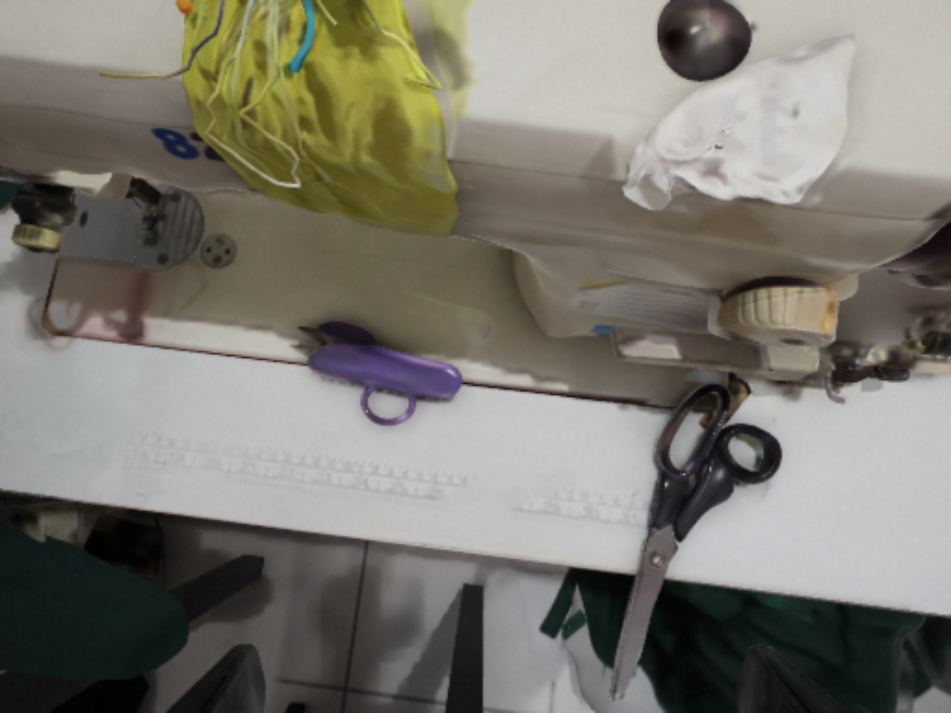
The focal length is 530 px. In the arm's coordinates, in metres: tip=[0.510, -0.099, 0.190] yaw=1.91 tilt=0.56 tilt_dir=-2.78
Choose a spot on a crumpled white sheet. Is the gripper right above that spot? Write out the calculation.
Crumpled white sheet: at (771, 123)
Where the gripper would land: (487, 498)
Error right in the image ≈ 0.081 m
Error up in the image ≈ 0.131 m
Image right, in the arm's axes = (cos(yaw), sin(yaw)) = (cos(1.91), sin(1.91)) = (-0.333, 0.943)
Image up, in the arm's axes = (-sin(yaw), cos(yaw)) = (-0.943, -0.333)
Move = error right × image right + error up × image up = 0.081 × (-0.333, 0.943) + 0.131 × (-0.943, -0.333) = (-0.151, 0.033) m
Goal = tip + move = (0.510, -0.099) + (-0.151, 0.033) = (0.359, -0.066) m
Length of the move = √((-0.151)² + 0.033²) = 0.155 m
Lined up (within 0.02 m)? 0.155 ≥ 0.02, so no
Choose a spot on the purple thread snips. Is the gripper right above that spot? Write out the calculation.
Purple thread snips: at (361, 350)
Where the gripper would land: (487, 498)
Error right in the image ≈ -0.085 m
Error up in the image ≈ 0.100 m
Image right, in the arm's axes = (cos(yaw), sin(yaw)) = (cos(1.91), sin(1.91)) = (-0.333, 0.943)
Image up, in the arm's axes = (-sin(yaw), cos(yaw)) = (-0.943, -0.333)
Move = error right × image right + error up × image up = -0.085 × (-0.333, 0.943) + 0.100 × (-0.943, -0.333) = (-0.066, -0.113) m
Goal = tip + move = (0.510, -0.099) + (-0.066, -0.113) = (0.444, -0.212) m
Length of the move = √((-0.066)² + (-0.113)²) = 0.131 m
Lined up (within 0.02 m)? 0.131 ≥ 0.02, so no
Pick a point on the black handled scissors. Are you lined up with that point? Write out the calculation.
Black handled scissors: at (719, 465)
Where the gripper would land: (487, 498)
Error right in the image ≈ 0.151 m
Error up in the image ≈ 0.023 m
Image right, in the arm's axes = (cos(yaw), sin(yaw)) = (cos(1.91), sin(1.91)) = (-0.333, 0.943)
Image up, in the arm's axes = (-sin(yaw), cos(yaw)) = (-0.943, -0.333)
Move = error right × image right + error up × image up = 0.151 × (-0.333, 0.943) + 0.023 × (-0.943, -0.333) = (-0.072, 0.135) m
Goal = tip + move = (0.510, -0.099) + (-0.072, 0.135) = (0.438, 0.036) m
Length of the move = √((-0.072)² + 0.135²) = 0.153 m
Lined up (within 0.02 m)? 0.153 ≥ 0.02, so no
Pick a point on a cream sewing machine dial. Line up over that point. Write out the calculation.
Cream sewing machine dial: at (779, 325)
Where the gripper would land: (487, 498)
Error right in the image ≈ 0.122 m
Error up in the image ≈ 0.087 m
Image right, in the arm's axes = (cos(yaw), sin(yaw)) = (cos(1.91), sin(1.91)) = (-0.333, 0.943)
Image up, in the arm's axes = (-sin(yaw), cos(yaw)) = (-0.943, -0.333)
Move = error right × image right + error up × image up = 0.122 × (-0.333, 0.943) + 0.087 × (-0.943, -0.333) = (-0.123, 0.086) m
Goal = tip + move = (0.510, -0.099) + (-0.123, 0.086) = (0.387, -0.013) m
Length of the move = √((-0.123)² + 0.086²) = 0.150 m
Lined up before the move (within 0.02 m)? 0.150 ≥ 0.02, so no
